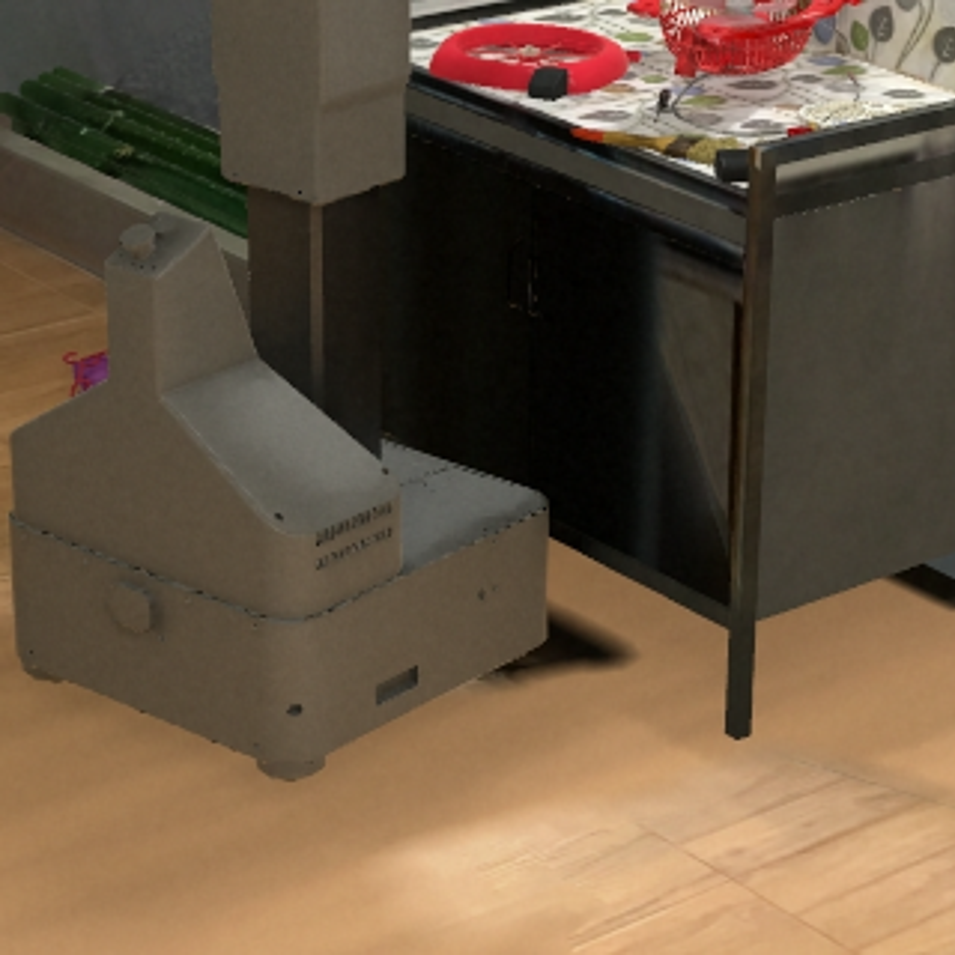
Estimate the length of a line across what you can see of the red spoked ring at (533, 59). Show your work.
Real size ≈ 24.3 cm
Endpoints: (439, 46), (626, 73)
Size in the image = √((626 - 439)² + (73 - 46)²) = 189 px
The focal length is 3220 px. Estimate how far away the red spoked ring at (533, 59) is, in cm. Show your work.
Distance from the camera = focal length × real size / size in the image = 3220 × 24.3 / 189 = 414.0 cm
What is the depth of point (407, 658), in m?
3.878
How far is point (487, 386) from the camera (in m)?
4.221
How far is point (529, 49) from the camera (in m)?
4.181
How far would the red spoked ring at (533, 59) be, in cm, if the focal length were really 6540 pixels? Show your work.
Distance from the camera = focal length × real size / size in the image = 6540 × 24.3 / 189 = 840.9 cm
